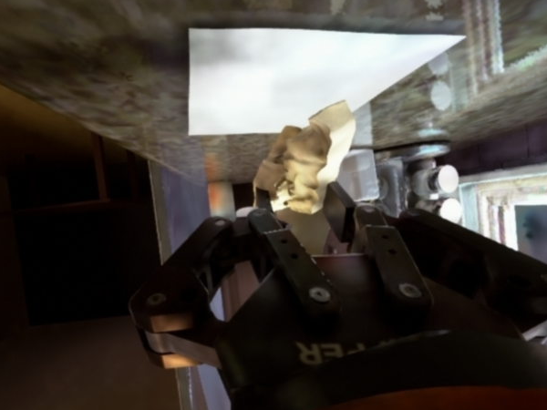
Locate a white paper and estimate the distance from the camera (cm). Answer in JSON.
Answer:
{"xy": [270, 75], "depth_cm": 17.1}

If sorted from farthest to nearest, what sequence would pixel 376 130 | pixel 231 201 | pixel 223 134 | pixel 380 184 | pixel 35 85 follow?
pixel 231 201 > pixel 380 184 > pixel 376 130 > pixel 223 134 > pixel 35 85

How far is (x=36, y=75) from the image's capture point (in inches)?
5.26

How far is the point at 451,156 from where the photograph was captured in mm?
700

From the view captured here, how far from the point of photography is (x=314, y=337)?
0.070 metres

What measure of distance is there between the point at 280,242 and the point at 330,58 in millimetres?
121

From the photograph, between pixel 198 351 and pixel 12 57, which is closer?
pixel 198 351

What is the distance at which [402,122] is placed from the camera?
352mm

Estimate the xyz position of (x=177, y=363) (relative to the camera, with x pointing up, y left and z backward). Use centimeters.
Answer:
(-5.2, 3.2, -8.2)

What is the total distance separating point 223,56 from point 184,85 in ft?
0.140

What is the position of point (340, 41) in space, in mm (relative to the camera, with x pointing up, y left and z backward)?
(82, -32, -148)

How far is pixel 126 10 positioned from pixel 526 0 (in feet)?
0.605

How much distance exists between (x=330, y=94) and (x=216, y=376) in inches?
31.53

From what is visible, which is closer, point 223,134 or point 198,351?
point 198,351

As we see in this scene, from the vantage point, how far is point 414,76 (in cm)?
21.8

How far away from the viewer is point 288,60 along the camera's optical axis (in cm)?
15.8

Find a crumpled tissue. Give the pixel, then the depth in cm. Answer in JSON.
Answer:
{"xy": [304, 169], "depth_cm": 15.6}

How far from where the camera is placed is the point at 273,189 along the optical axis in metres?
0.156

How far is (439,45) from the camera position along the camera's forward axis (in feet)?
0.559
